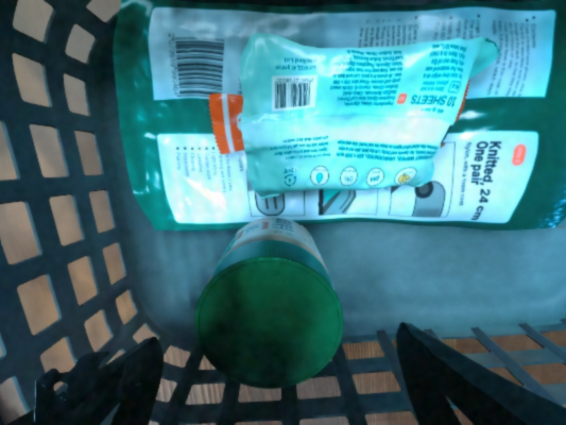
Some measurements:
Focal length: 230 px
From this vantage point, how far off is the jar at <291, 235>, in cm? About 12.6 centimeters.
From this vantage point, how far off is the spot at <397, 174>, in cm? About 13.9 centimeters.
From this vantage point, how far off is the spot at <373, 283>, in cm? About 18.8 centimeters.
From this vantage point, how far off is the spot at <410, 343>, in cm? About 8.2 centimeters.
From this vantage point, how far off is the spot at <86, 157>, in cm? About 18.9 centimeters.
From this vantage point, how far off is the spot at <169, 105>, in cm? About 14.3 centimeters.
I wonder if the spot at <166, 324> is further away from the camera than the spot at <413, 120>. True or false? True.
